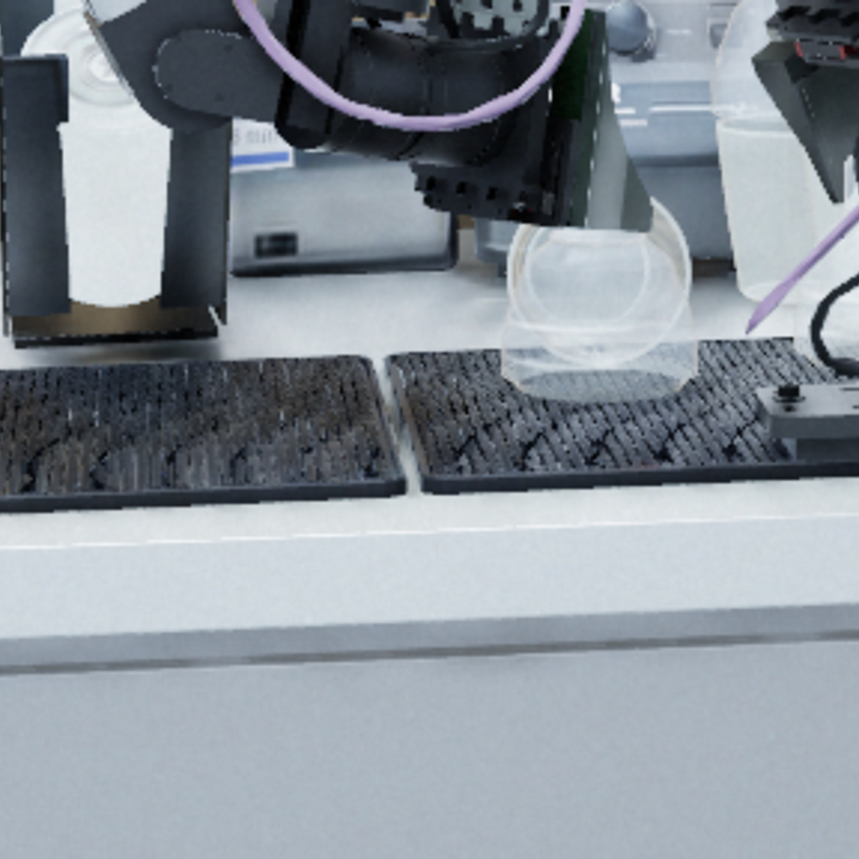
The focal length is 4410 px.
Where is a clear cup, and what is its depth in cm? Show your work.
Location: (598, 335)
Edges: (507, 320), (691, 320)
Apparent size = 691 − 507 = 184 px
Physical size ≈ 8.7 cm
Distance = focal length × physical size ÷ apparent size = 4410 × 8.7 ÷ 184 = 208.5 cm
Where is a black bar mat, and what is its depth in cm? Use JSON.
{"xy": [87, 463], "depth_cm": 196.0}
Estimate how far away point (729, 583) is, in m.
1.865
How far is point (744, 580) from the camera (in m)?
1.865
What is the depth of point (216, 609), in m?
1.850
